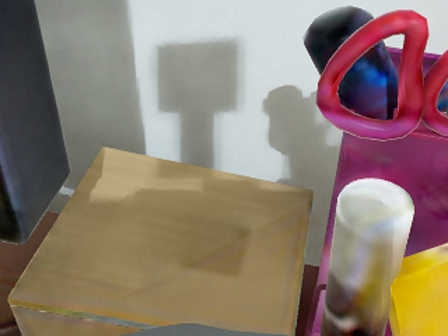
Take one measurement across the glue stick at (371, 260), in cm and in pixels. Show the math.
True span: about 1.9 cm
Opposite edges: (330, 255), (401, 265)
Span in the image = sqrt((401 - 330)^2 + (265 - 255)^2) = 72 px
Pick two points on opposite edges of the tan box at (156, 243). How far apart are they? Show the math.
True span: about 8.4 cm
Opposite edges: (53, 225), (303, 271)
Span in the image = sqrt((303 - 53)^2 + (271 - 225)^2) = 254 px
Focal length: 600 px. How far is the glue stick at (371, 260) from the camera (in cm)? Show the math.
Depth = focal length * true span / span in the image = 600 * 1.9 / 72 = 15.8 cm
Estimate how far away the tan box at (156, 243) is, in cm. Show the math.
Depth = focal length * true span / span in the image = 600 * 8.4 / 254 = 19.8 cm
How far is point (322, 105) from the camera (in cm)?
16.0
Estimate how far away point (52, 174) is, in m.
0.158
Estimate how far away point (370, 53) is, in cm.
15.9
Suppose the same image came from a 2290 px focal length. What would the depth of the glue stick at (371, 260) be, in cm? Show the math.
Depth = focal length * true span / span in the image = 2290 * 1.9 / 72 = 60.4 cm
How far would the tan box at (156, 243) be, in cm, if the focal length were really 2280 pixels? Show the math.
Depth = focal length * true span / span in the image = 2280 * 8.4 / 254 = 75.4 cm
